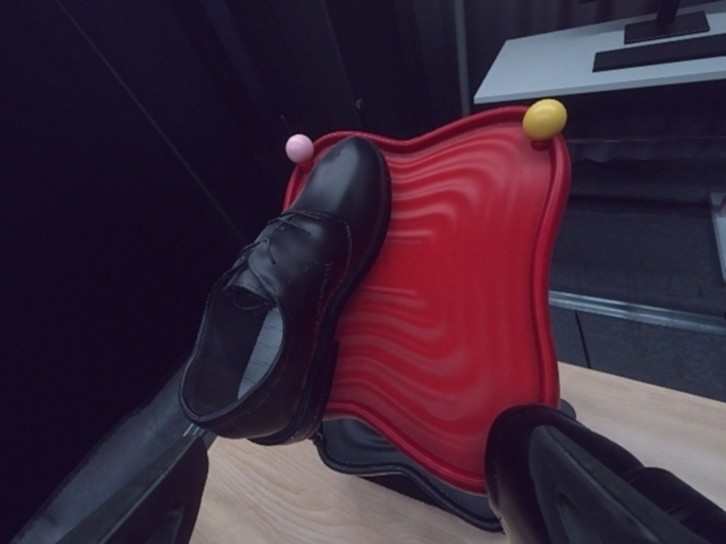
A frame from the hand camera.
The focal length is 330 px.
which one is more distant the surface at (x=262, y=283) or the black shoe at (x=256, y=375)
black shoe at (x=256, y=375)
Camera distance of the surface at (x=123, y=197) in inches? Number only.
52.3
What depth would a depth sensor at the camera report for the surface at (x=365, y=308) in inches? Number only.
11.7
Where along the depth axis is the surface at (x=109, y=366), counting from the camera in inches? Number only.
56.9
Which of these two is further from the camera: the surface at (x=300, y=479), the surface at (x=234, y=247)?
surface at (x=234, y=247)
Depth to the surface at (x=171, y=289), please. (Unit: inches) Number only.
63.2
